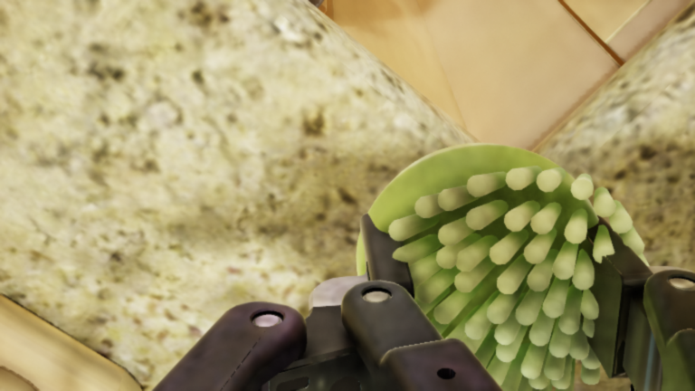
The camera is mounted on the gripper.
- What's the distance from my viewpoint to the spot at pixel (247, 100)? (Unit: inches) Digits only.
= 9.4
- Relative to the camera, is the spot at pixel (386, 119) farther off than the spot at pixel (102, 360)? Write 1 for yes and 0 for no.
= 0
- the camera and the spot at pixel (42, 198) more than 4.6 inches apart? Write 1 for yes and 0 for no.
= 1
